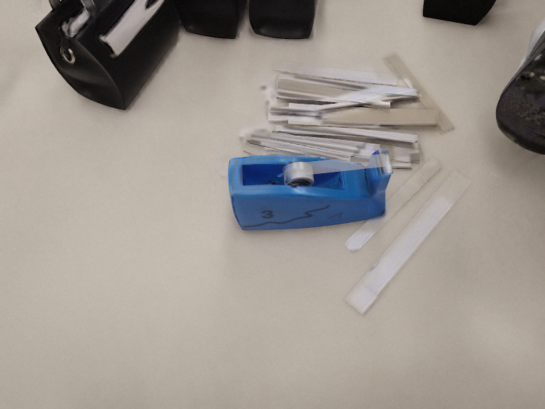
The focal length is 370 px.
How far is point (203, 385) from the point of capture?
45.4 cm

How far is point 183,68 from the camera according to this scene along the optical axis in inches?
25.86

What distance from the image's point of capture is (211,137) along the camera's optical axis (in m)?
0.596

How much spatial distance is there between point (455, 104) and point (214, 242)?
1.473 ft

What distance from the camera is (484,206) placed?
528 millimetres

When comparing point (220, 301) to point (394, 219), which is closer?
point (220, 301)

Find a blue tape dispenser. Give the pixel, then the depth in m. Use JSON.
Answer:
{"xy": [287, 182], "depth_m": 0.463}

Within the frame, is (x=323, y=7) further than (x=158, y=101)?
Yes

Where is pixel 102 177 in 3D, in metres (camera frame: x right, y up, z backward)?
(-0.268, 0.042, -0.576)

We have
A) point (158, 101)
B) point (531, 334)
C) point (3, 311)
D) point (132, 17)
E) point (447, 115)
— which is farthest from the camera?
point (158, 101)

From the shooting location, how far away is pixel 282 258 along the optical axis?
512 mm

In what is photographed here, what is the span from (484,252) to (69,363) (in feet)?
1.876

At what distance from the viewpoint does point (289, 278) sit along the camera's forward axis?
0.500 metres

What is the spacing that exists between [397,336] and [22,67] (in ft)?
2.561

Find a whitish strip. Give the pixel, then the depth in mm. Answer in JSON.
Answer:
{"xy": [392, 204], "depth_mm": 533}

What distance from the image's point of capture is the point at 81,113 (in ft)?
2.059

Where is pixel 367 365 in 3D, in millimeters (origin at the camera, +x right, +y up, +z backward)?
(119, -200, -454)

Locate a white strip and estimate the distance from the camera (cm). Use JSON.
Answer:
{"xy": [419, 231], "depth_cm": 51.6}

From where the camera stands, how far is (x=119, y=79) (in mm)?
558

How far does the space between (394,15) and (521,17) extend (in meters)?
0.227
